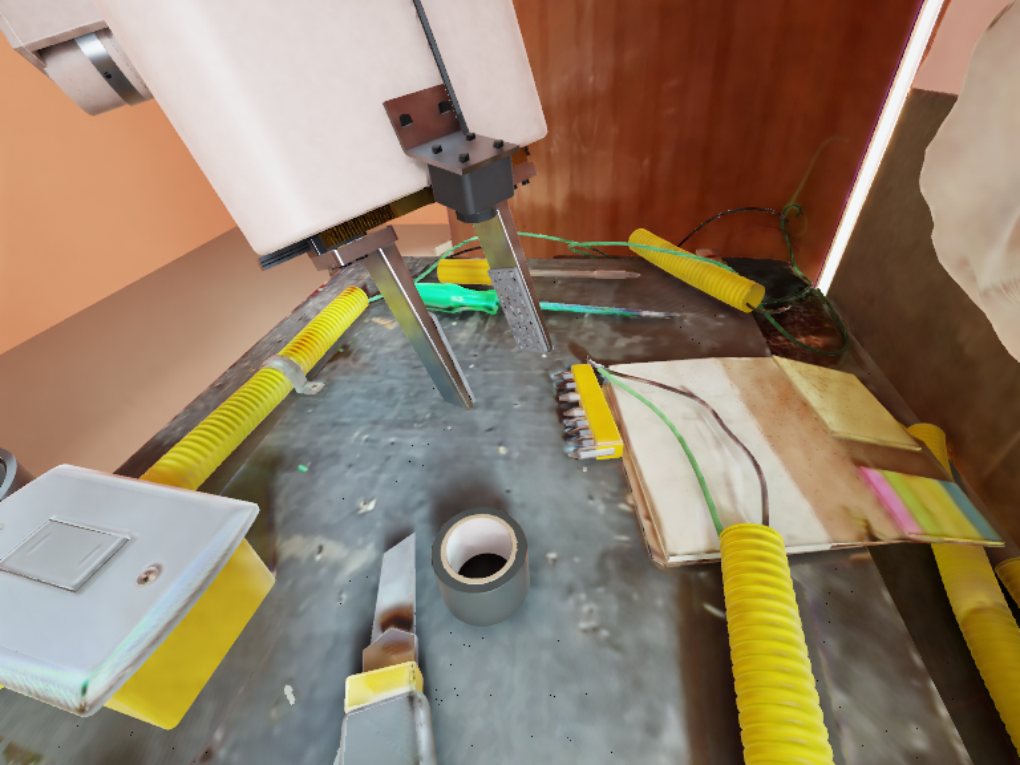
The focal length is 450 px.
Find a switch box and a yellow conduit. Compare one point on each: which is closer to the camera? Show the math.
Switch box: pixel (198, 579), depth ≈ 16.0 cm
Yellow conduit: pixel (242, 421), depth ≈ 27.2 cm
Depths: 16.0 < 27.2
Answer: switch box
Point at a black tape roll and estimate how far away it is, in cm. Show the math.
Position in the image: (474, 604)
Opposite edges: (434, 570), (528, 563)
Apparent size = √((528 − 434)² + (570 − 563)²) = 94 px
Physical size ≈ 3.8 cm
Distance = focal length × physical size / apparent size = 450 × 3.8 / 94 = 18.2 cm
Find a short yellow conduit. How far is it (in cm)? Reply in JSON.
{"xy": [691, 267], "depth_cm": 40.0}
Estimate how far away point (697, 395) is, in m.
0.282
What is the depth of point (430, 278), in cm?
46.4
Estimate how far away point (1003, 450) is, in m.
0.301
